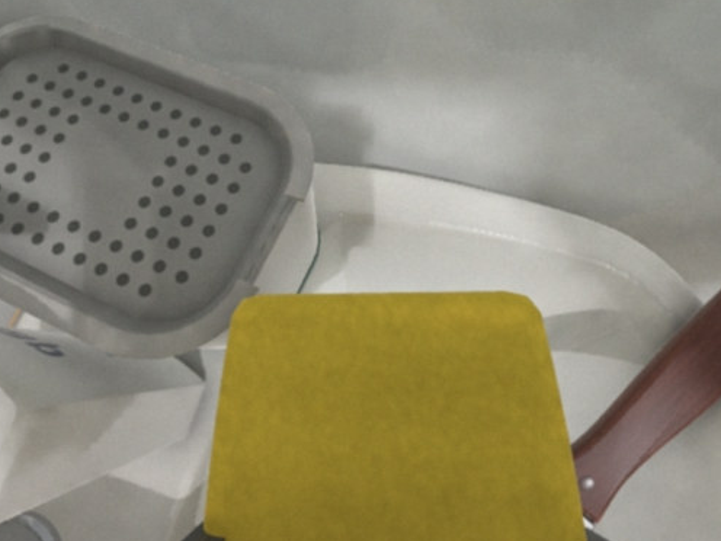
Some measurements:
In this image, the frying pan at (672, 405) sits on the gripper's right.
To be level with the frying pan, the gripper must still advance 4.0 inches.
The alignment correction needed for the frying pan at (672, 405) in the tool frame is 6.1 inches right and 1.3 inches down.
